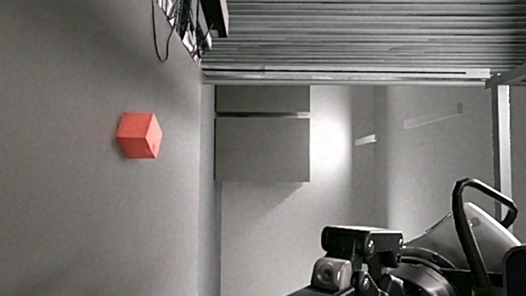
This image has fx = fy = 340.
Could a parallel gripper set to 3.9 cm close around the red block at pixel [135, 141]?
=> nope
